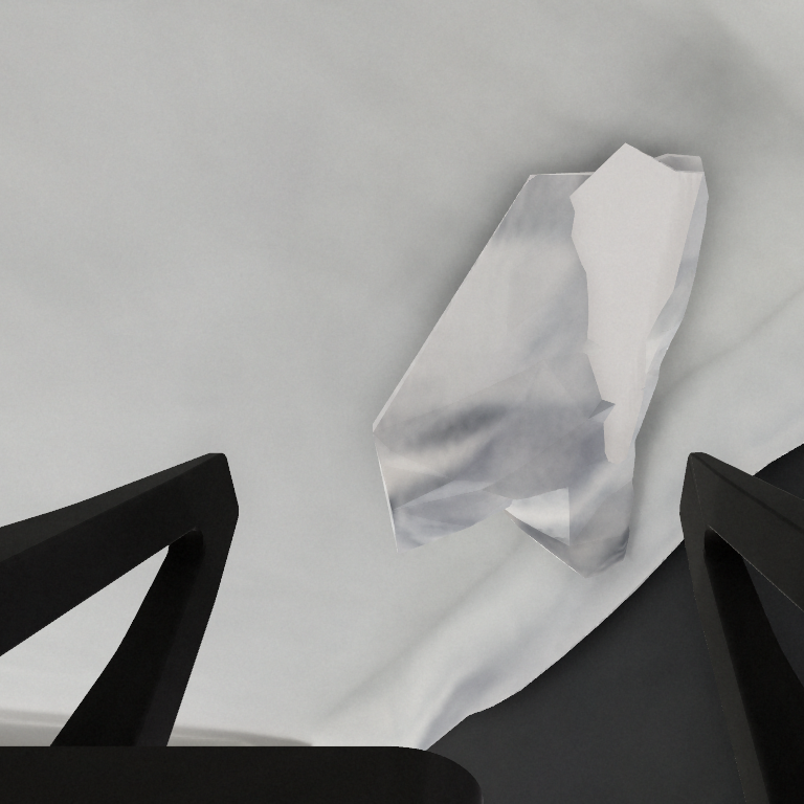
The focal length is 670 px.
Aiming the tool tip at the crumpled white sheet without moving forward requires 0.8 centimeters to the right and 0.8 centimeters up.
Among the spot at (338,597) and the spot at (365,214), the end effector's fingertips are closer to the spot at (365,214).
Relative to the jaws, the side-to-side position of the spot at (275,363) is 3.9 centimeters to the left.
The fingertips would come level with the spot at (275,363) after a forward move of 2.4 centimeters.
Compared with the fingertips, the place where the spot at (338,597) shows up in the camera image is lower.
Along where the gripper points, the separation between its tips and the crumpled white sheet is 0.9 centimeters.
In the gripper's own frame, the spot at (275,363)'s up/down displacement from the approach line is 1.3 centimeters up.
